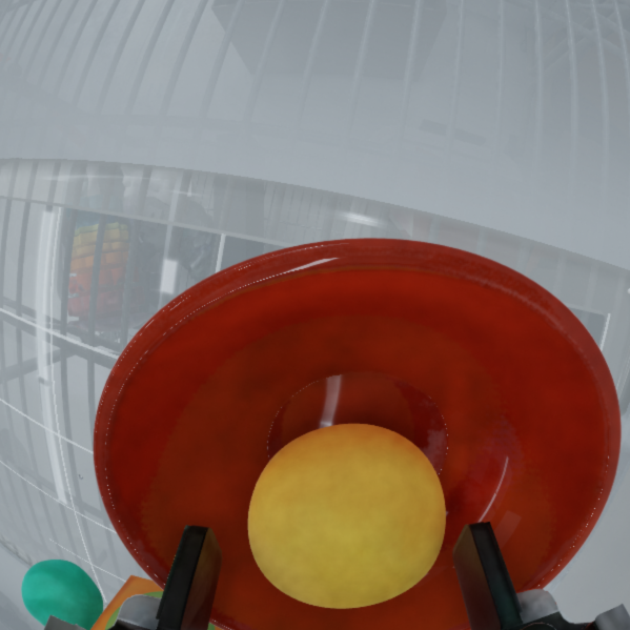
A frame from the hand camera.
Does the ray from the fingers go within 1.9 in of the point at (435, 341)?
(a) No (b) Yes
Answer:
a
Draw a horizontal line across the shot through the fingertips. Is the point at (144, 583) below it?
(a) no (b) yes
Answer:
b
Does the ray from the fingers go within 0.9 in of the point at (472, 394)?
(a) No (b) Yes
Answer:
a
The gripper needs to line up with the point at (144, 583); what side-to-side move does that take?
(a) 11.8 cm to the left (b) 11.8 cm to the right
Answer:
a
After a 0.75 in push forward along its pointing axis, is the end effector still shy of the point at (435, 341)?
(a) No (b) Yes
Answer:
b
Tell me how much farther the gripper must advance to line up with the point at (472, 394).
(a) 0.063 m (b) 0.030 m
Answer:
b
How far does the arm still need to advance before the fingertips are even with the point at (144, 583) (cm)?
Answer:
1.0 cm
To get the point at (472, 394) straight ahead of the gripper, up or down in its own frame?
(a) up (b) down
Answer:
a
